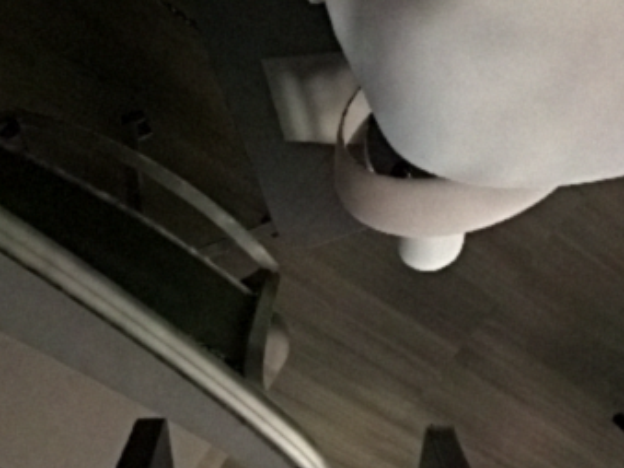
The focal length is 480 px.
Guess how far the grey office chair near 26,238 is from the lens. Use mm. Approx. 138 mm
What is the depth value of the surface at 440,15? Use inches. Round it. Approx. 4 in
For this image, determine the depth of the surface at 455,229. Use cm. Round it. Approx. 18 cm
